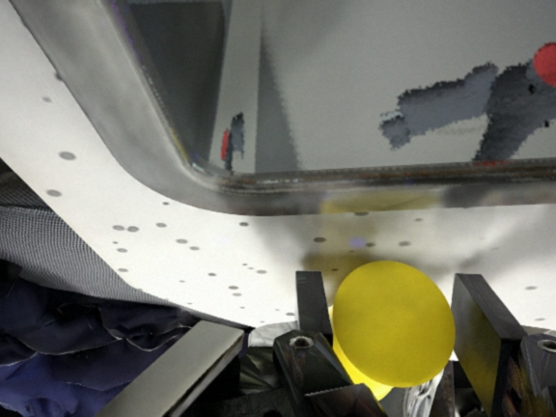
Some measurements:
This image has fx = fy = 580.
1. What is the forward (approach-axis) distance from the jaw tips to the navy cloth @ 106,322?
0.305 metres
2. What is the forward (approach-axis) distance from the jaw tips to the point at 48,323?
0.291 metres
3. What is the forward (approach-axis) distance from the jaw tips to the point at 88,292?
0.300 metres
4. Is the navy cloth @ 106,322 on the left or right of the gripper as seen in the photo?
left
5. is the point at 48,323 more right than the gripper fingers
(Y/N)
N
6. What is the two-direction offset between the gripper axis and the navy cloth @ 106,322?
0.183 metres to the left, 0.174 metres down
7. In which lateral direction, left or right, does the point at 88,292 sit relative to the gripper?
left
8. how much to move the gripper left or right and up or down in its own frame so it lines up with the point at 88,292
0.194 metres to the left, 0.143 metres down
